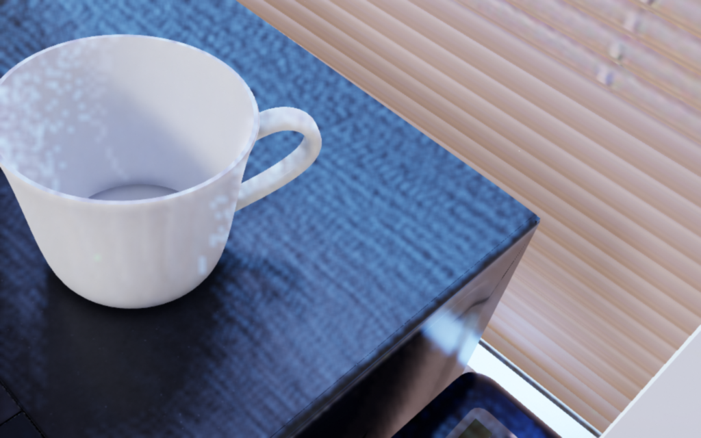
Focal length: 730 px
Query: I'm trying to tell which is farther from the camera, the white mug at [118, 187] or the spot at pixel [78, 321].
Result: The white mug at [118, 187]
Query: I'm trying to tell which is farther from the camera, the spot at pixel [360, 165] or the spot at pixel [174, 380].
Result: The spot at pixel [360, 165]
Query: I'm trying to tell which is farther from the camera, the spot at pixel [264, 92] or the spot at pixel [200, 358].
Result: The spot at pixel [264, 92]
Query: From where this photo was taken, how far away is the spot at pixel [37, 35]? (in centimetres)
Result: 45.0 centimeters
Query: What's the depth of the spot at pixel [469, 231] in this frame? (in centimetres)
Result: 39.4 centimeters
